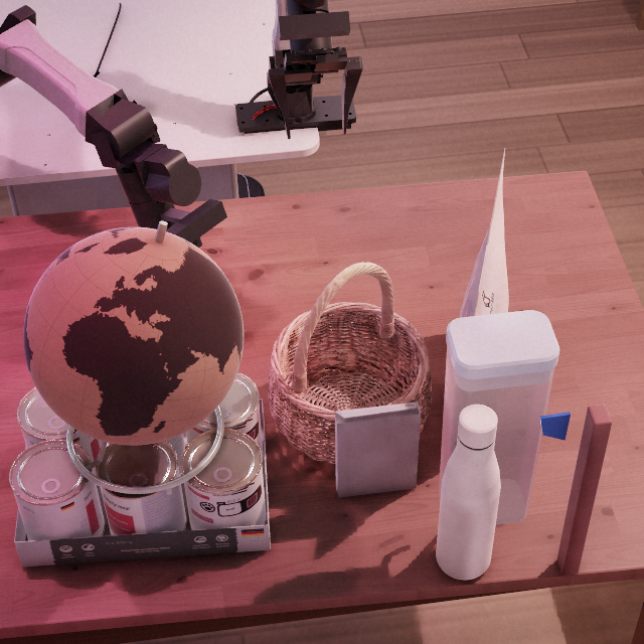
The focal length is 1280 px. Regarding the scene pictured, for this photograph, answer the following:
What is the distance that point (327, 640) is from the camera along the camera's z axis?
2.322 meters

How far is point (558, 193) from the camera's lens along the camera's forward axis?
2.043 m

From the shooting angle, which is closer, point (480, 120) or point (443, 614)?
point (443, 614)

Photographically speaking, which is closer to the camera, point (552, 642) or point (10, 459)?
point (10, 459)

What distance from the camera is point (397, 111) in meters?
3.445

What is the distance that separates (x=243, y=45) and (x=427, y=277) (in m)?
0.667

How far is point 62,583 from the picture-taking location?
1547mm

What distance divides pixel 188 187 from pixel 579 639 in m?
1.169

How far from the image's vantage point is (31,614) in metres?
1.518

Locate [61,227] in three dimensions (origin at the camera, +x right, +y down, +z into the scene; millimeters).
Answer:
(-408, -148, 2005)

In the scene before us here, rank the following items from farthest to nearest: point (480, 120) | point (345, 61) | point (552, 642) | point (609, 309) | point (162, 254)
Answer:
point (480, 120) > point (552, 642) > point (609, 309) > point (345, 61) > point (162, 254)

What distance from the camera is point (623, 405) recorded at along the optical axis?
5.678ft

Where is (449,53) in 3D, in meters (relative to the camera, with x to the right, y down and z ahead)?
(0.362, -0.762, 3.632)

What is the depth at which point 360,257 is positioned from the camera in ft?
6.386

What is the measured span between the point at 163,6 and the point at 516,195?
0.818 metres

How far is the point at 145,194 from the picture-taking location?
1732 millimetres

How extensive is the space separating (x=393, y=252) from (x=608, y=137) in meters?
1.582
